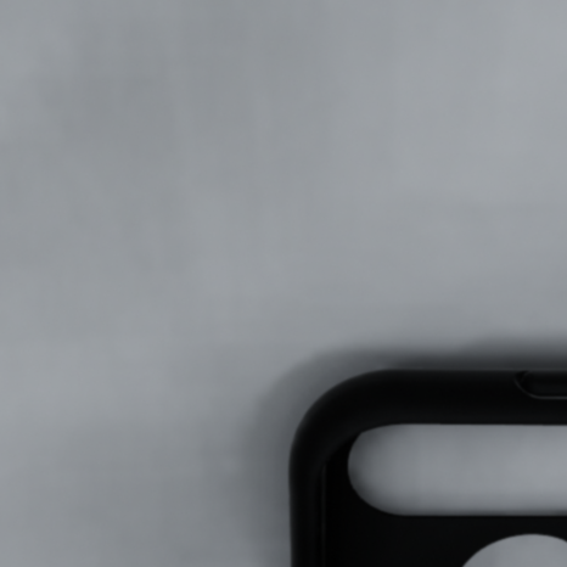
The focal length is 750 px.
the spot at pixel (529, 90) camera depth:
8.4 cm.
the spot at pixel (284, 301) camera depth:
9.4 cm.
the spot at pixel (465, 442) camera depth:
10.1 cm.
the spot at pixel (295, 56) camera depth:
8.4 cm.
